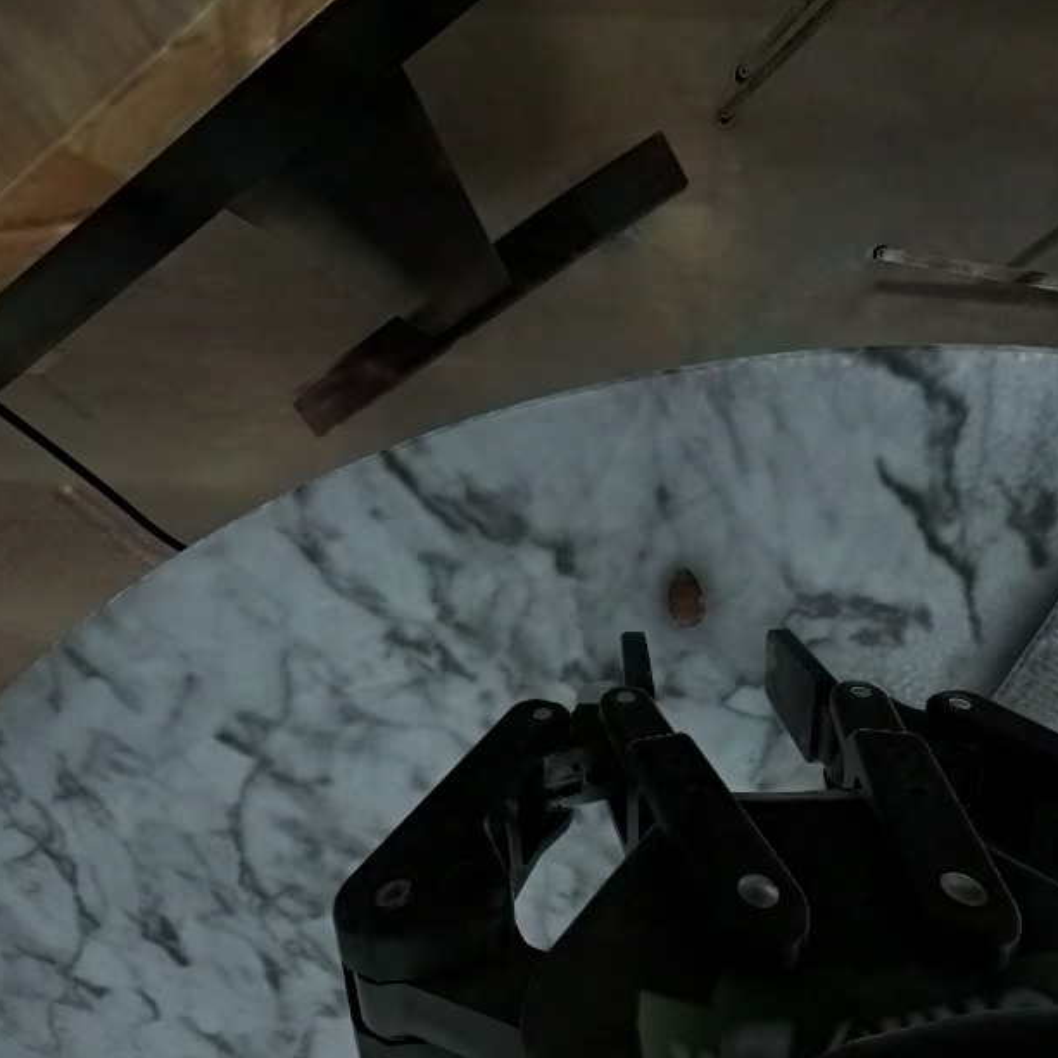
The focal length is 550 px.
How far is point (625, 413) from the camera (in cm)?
18.0
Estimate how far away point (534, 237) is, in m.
0.727
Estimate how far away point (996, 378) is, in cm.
17.7
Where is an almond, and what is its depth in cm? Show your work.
Pixel: (680, 587)
Endpoints: (686, 567), (686, 628)
Size in pixels = 628 − 567 = 61 px
True size ≈ 2.1 cm
Distance = focal length × true size ÷ size in pixels = 550 × 2.1 ÷ 61 = 18.9 cm
